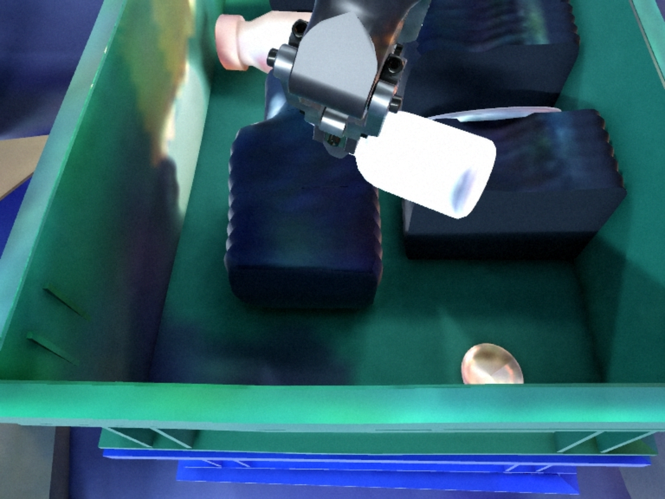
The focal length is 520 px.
Distance of the surface at (249, 381) relative to the surface at (296, 76)?
A: 62 cm
B: 32 cm
Answer: B: 32 cm
Taking 76 cm as the threshold, is the surface at (249, 381) beyond it from the camera?
A: Yes
B: No
Answer: B: No
Depth of the white squeeze bottle @ (442, 169) from the viewer?
A: 23 cm
B: 38 cm
Answer: A: 23 cm
